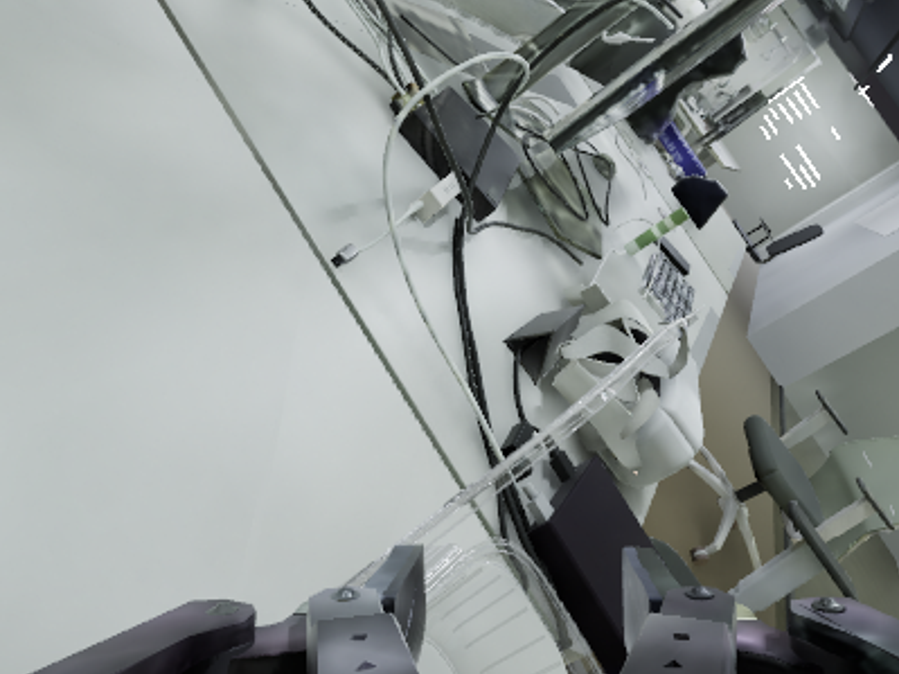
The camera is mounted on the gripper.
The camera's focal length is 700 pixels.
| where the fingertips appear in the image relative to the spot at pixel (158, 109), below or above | below |
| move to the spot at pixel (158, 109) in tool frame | left: 22.4 cm / up: 20.5 cm / forward: 23.8 cm |
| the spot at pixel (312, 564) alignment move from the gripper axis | left: 10.2 cm / down: 4.1 cm |
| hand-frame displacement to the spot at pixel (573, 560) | right: 3.0 cm / down: 7.8 cm / forward: 32.3 cm |
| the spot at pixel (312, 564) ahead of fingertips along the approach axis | 17.6 cm |
